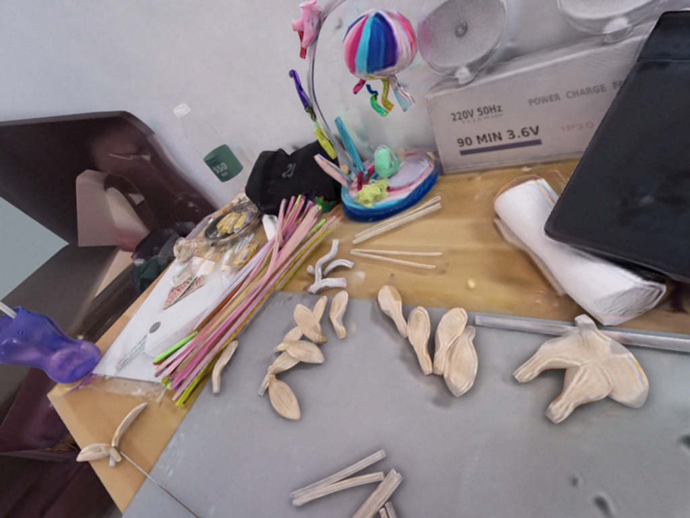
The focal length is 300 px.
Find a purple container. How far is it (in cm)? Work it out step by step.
Location: (25, 336)
Edge pixels: (39, 368), (55, 322)
Size in pixels = √((55 − 39)² + (368 − 322)²) = 49 px
Actual size ≈ 7.6 cm
Distance = focal length × actual size ÷ size in pixels = 300 × 7.6 ÷ 49 = 46.5 cm
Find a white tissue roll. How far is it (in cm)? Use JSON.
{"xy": [519, 203], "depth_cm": 31.6}
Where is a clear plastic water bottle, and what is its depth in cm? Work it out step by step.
Location: (208, 138)
Edge pixels: (204, 162), (226, 144)
Size in pixels = √((226 − 204)² + (162 − 144)²) = 28 px
Actual size ≈ 6.4 cm
Distance = focal length × actual size ÷ size in pixels = 300 × 6.4 ÷ 28 = 68.6 cm
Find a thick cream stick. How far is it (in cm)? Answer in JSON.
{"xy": [368, 235], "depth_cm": 43.3}
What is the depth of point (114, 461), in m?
0.356
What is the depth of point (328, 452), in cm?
26.3
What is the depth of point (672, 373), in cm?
20.2
